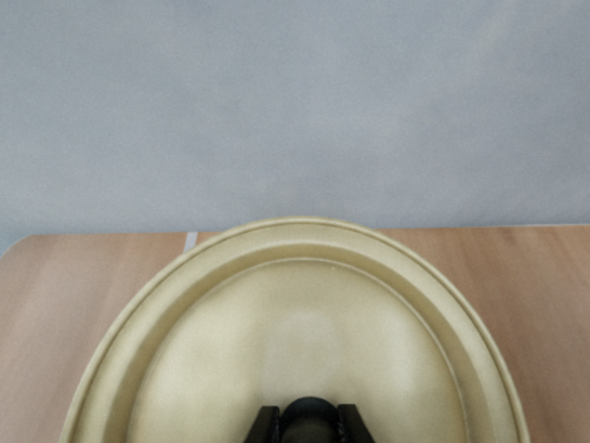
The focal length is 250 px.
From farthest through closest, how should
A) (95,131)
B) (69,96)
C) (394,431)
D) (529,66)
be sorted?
(95,131)
(69,96)
(529,66)
(394,431)

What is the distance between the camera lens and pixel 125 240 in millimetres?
288

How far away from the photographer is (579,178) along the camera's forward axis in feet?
0.591

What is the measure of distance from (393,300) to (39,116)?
0.218m

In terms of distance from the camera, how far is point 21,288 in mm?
274

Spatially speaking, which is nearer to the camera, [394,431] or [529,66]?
[394,431]

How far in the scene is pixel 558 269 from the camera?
0.225 meters

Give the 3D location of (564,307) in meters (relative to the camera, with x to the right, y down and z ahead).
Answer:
(0.240, 0.076, 0.210)

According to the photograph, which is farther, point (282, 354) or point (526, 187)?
point (526, 187)

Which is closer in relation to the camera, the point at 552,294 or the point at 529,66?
the point at 529,66

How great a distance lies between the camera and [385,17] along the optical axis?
0.097 metres

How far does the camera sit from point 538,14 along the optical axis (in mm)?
93

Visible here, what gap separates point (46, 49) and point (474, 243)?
0.338 m

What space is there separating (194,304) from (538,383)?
0.265m

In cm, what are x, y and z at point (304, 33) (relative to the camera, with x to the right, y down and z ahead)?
(0.4, -7.9, 10.4)

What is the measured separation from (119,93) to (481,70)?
0.181 metres

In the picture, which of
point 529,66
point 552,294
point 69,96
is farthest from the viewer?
point 552,294

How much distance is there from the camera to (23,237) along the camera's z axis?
0.305m

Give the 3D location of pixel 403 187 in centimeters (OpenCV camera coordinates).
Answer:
(8.9, -2.7, 19.7)

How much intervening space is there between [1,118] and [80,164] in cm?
4.2

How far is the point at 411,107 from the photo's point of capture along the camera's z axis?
0.132 meters

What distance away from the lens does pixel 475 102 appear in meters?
0.128

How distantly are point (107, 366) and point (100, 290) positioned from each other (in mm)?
212
